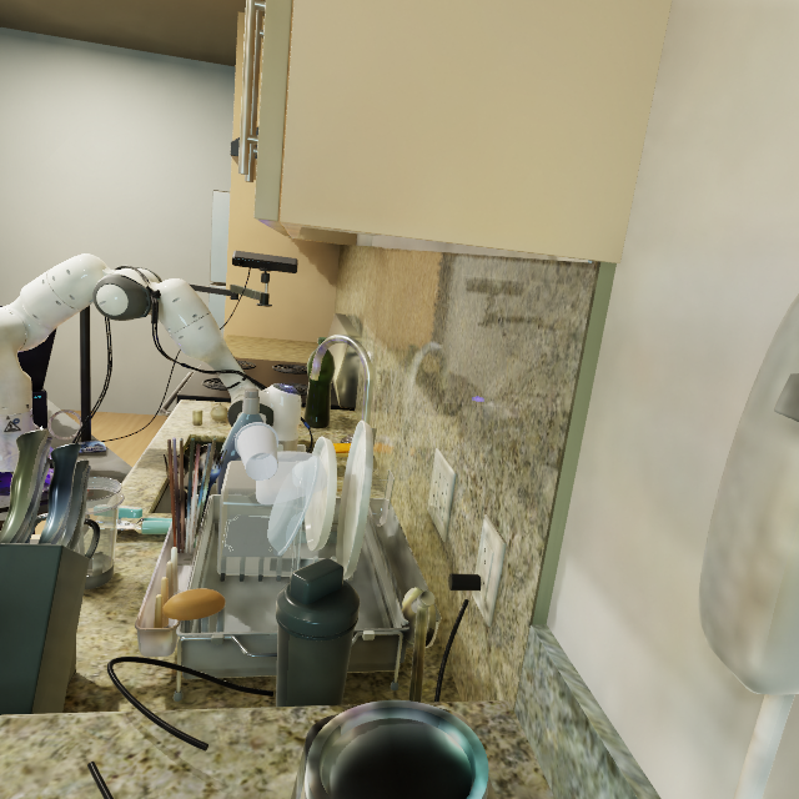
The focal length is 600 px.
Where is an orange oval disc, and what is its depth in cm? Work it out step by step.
Position in the image: (199, 598)
Endpoints: (191, 589), (196, 619)
Apparent size = √((196 - 191)² + (619 - 589)²) = 30 px
True size ≈ 3.9 cm
Distance from the camera = focal length × true size / apparent size = 600 × 3.9 / 30 = 78.0 cm
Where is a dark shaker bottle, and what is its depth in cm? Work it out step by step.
Position in the image: (307, 641)
Endpoints: (277, 632), (352, 632)
Apparent size = 352 - 277 = 75 px
True size ≈ 8.1 cm
Distance from the camera = focal length × true size / apparent size = 600 × 8.1 / 75 = 64.8 cm
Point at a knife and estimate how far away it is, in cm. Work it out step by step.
Position in the image: (63, 467)
Endpoints: (46, 544), (66, 444)
Apparent size = √((66 - 46)² + (544 - 444)²) = 102 px
True size ≈ 11.4 cm
Distance from the camera = focal length × true size / apparent size = 600 × 11.4 / 102 = 67.1 cm
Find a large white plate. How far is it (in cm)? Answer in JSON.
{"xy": [346, 551], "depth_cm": 100.2}
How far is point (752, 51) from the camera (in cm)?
38.5
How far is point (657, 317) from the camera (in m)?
0.465
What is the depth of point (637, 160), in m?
0.501
